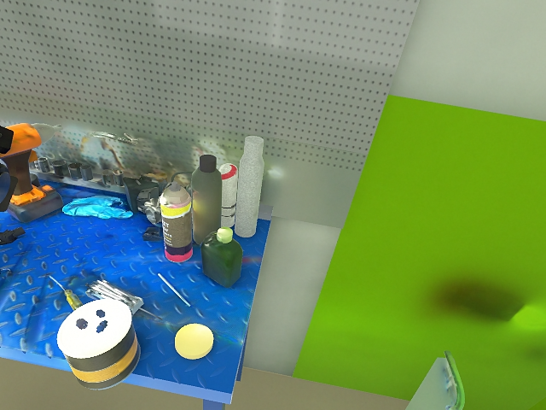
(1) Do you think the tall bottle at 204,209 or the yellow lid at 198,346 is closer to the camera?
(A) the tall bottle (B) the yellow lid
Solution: B
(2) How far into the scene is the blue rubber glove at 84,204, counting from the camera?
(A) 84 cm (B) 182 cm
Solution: A
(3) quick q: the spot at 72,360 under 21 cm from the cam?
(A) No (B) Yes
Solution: A
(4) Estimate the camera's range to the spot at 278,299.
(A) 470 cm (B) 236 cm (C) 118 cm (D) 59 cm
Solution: C
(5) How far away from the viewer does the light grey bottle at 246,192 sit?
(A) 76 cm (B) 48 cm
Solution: A
